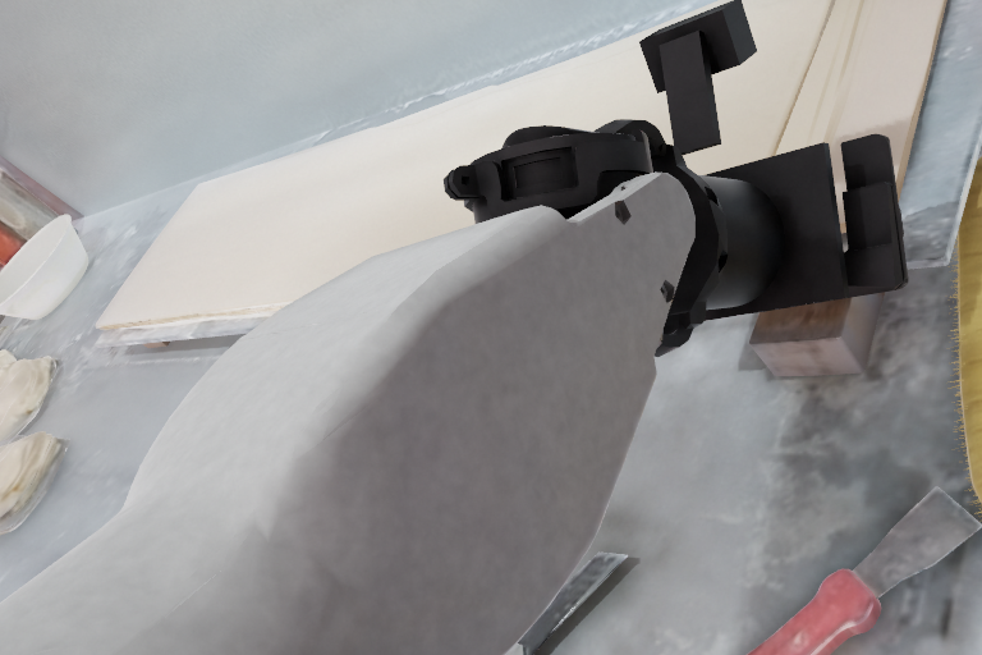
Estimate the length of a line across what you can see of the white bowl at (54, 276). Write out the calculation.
Physical span: about 16.4 cm
Edges: (2, 314), (79, 237)
Apparent span = sqrt((79 - 2)^2 + (314 - 237)^2) = 109 px
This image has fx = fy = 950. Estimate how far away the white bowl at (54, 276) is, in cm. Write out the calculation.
Distance = focal length * physical span / apparent span = 950 * 16.4 / 109 = 142.9 cm
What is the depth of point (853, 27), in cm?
58.8
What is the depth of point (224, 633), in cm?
19.1
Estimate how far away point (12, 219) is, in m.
1.59
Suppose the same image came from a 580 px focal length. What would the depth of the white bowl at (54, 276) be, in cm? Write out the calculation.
Distance = focal length * physical span / apparent span = 580 * 16.4 / 109 = 87.3 cm
